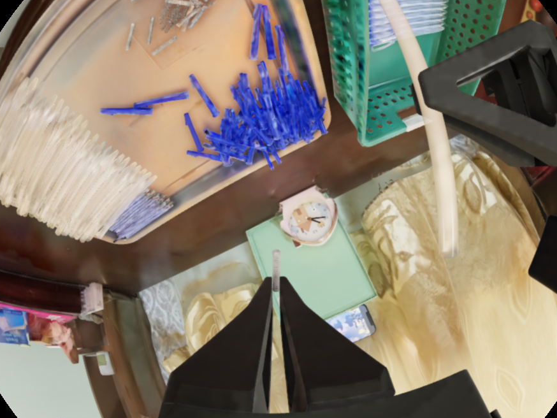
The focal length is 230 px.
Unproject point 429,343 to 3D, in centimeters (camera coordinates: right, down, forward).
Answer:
(27.3, 24.2, 30.4)

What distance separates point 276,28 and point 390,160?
1.354ft

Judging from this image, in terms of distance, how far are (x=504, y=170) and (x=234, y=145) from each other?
0.667 meters

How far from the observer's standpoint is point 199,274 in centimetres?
63.8

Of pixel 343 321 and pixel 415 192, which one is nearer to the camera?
pixel 343 321

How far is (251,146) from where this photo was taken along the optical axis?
0.860ft

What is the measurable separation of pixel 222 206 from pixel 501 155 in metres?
0.388

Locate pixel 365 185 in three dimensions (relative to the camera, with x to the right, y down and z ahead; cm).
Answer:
(23.4, -6.3, 58.8)

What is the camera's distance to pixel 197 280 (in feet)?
2.076

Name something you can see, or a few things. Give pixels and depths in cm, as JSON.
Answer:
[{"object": "dark red case", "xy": [44, 298], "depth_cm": 32.7}, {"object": "pen barrel", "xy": [85, 188], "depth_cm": 19.4}]

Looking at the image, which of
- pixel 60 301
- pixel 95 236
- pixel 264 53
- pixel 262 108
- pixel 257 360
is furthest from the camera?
pixel 60 301

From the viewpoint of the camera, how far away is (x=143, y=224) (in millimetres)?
314

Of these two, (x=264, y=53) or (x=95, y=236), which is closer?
(x=264, y=53)

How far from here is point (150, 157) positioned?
24.1cm

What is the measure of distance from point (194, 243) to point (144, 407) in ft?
1.590

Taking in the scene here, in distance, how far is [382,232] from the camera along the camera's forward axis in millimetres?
432

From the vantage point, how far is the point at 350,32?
5.60 inches

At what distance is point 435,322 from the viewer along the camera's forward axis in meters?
0.314
